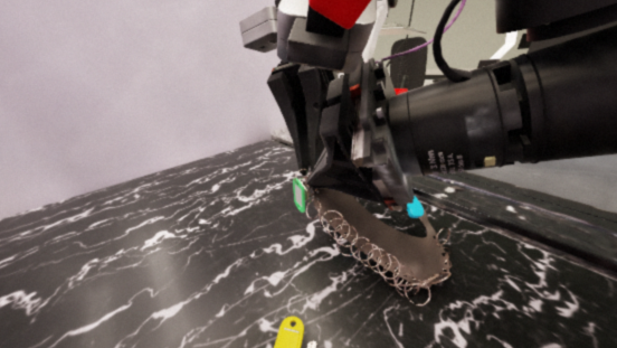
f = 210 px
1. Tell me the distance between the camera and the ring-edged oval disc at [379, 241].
around 9.1 inches
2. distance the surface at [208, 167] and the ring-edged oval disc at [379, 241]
around 16.6 inches
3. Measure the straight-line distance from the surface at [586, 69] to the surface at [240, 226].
around 12.7 inches
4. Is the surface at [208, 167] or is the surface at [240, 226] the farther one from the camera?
the surface at [208, 167]
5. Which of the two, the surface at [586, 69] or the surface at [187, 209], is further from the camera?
the surface at [187, 209]
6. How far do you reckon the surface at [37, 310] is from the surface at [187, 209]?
around 7.3 inches
